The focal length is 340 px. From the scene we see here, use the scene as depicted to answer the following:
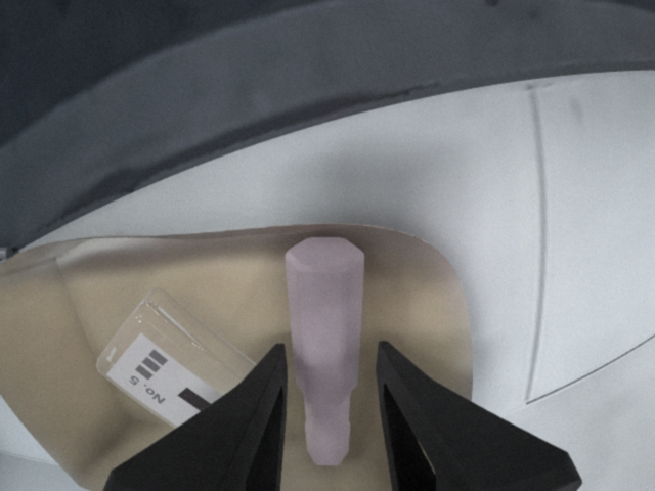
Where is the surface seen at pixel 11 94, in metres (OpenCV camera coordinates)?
(-0.120, -0.057, 0.080)

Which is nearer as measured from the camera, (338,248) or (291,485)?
(338,248)

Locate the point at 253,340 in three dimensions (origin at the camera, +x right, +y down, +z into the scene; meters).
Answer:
(-0.028, 0.035, 0.122)

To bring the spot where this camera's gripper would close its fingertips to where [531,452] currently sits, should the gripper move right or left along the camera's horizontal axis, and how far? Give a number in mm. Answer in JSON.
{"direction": "right", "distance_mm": 32}

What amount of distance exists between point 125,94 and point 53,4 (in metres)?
0.052

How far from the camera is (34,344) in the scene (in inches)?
3.90

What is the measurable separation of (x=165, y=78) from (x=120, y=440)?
0.169m

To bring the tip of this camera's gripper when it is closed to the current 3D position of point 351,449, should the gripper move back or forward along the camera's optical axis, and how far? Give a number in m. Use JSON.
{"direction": "forward", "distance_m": 0.030}

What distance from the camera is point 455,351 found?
11.3 centimetres

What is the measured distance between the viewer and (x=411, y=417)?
0.070 m

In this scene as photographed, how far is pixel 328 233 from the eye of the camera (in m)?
0.104

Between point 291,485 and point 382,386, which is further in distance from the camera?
point 291,485

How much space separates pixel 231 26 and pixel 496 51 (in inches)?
3.20

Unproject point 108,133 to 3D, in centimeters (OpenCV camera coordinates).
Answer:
(-7.1, -3.7, 9.1)

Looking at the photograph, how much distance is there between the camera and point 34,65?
0.255 feet

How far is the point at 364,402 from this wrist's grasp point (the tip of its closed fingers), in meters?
0.043

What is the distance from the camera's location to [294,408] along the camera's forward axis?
0.138 m

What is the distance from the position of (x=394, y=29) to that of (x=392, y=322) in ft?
0.319

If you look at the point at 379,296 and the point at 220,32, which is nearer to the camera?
the point at 220,32

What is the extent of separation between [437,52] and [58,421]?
214mm

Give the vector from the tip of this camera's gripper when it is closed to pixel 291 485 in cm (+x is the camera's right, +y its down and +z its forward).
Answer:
(-1.8, 7.3, 1.7)

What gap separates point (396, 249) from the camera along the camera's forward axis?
0.344ft

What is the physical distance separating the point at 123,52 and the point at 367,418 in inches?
6.74

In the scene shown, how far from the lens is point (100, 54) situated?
0.081m

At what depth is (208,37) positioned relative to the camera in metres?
0.082
